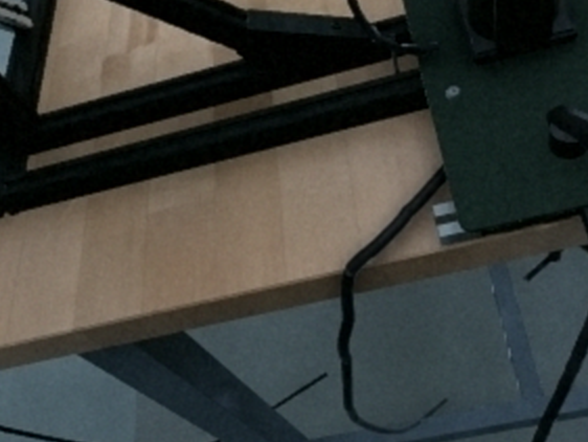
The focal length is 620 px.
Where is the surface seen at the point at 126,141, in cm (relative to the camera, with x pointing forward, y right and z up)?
(47.9, -12.2, 5.7)

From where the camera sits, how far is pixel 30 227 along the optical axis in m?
0.46

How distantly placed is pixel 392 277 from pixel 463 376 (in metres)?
0.76

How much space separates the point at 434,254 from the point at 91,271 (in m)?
0.23

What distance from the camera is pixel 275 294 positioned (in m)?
0.38

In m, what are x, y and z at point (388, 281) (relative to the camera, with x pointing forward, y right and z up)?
(0.374, 0.058, -0.038)

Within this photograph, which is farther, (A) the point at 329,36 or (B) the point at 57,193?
(B) the point at 57,193

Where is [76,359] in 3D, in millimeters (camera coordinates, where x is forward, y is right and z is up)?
(1322, -453, -293)

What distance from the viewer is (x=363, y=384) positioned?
43.11 inches

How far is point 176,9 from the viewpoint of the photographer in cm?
40.5

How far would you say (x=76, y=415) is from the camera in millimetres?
1245

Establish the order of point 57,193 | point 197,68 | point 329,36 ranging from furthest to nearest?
point 197,68 → point 57,193 → point 329,36

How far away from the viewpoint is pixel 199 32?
1.375ft

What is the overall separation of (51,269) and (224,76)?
17.8cm

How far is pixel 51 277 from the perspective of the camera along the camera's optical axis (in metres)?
0.43

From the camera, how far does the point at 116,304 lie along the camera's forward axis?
1.304 ft

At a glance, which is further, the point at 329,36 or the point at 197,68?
the point at 197,68

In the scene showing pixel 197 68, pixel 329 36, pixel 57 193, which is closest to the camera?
pixel 329 36

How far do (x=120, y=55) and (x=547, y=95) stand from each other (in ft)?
1.14

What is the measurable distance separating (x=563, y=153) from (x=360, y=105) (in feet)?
0.44

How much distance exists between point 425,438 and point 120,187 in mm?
592

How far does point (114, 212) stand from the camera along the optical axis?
44.3cm
